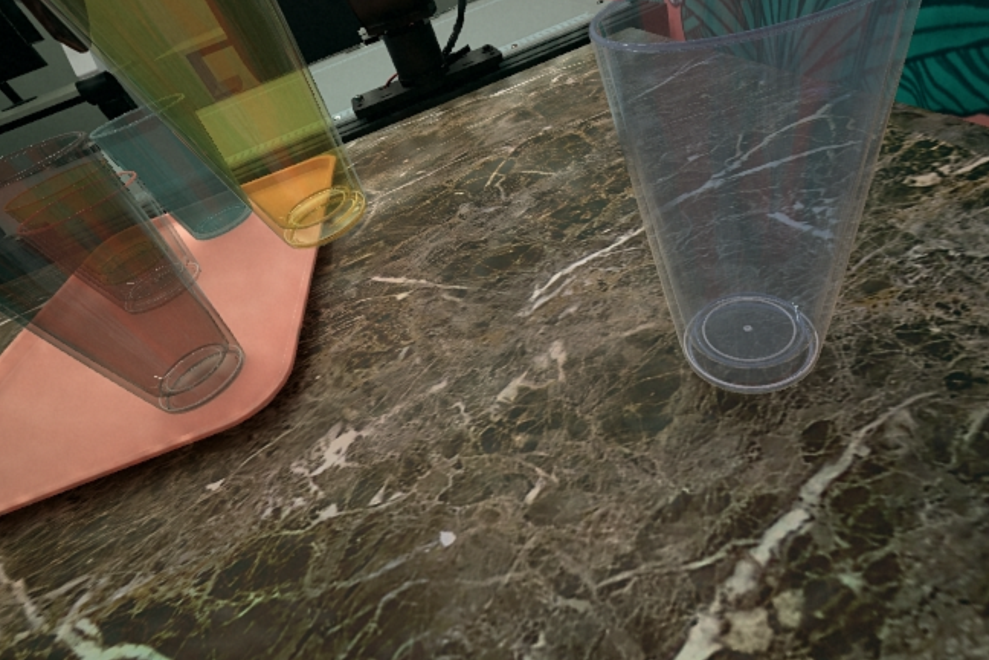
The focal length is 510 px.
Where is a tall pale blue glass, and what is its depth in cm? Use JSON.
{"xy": [713, 51], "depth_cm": 11.1}
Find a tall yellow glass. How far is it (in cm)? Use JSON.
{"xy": [244, 89], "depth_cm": 22.2}
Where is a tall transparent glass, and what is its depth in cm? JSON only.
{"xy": [69, 289], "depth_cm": 22.8}
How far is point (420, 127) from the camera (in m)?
0.573
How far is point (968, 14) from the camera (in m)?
0.338
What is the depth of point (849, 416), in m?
0.188
